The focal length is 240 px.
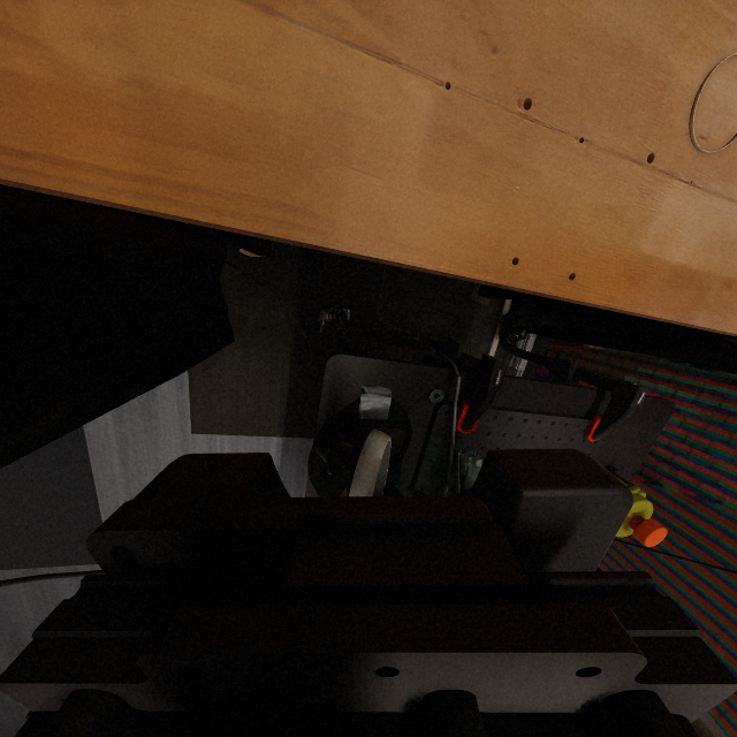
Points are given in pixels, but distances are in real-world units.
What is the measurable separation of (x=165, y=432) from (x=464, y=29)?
1.488m

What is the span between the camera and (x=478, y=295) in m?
1.177

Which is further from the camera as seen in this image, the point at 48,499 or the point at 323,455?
the point at 48,499

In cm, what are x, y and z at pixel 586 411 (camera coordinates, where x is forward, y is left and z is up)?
(37.8, -34.4, -6.8)

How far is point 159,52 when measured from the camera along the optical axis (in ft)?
0.550

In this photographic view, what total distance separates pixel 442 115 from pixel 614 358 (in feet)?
3.678

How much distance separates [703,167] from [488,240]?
0.264m

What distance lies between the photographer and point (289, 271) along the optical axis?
3.262 ft

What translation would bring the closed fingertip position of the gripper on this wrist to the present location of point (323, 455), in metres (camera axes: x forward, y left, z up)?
(0.120, 0.055, -0.021)

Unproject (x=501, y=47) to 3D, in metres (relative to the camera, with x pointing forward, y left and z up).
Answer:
(0.201, -0.112, 0.269)

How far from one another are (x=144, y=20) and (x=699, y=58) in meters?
0.479

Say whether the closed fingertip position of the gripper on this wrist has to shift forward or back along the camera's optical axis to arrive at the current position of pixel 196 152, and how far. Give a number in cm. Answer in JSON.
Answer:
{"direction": "forward", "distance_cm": 4.0}

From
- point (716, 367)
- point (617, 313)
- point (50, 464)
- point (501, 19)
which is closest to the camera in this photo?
point (501, 19)

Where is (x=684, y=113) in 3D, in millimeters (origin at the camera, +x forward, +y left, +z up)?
(245, -323, 261)

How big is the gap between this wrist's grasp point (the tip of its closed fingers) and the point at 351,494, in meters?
0.036

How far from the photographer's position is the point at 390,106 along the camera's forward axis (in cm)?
20.0

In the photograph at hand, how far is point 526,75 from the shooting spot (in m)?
0.211

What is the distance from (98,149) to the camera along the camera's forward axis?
0.582 feet

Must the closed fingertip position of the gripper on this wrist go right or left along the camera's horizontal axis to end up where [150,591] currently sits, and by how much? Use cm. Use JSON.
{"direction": "left", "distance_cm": 3.5}

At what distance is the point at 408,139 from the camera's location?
0.210m

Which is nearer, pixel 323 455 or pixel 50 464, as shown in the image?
pixel 323 455

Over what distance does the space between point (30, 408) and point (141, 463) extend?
111.4 centimetres

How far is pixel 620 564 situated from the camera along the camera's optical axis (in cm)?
83.9

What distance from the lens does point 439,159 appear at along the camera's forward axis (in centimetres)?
21.9

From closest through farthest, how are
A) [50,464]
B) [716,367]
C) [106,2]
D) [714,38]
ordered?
1. [106,2]
2. [714,38]
3. [716,367]
4. [50,464]

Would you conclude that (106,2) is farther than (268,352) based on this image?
No

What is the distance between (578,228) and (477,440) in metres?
0.278
